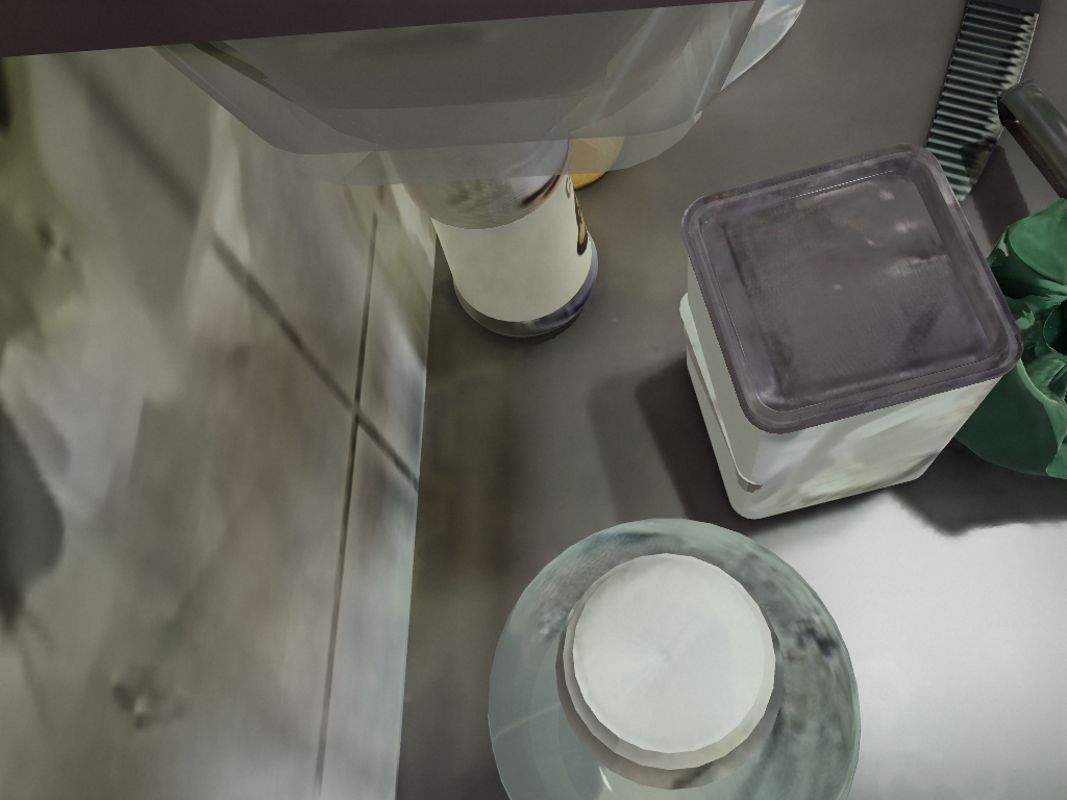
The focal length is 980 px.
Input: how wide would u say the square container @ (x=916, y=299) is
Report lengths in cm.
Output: 10.5 cm.
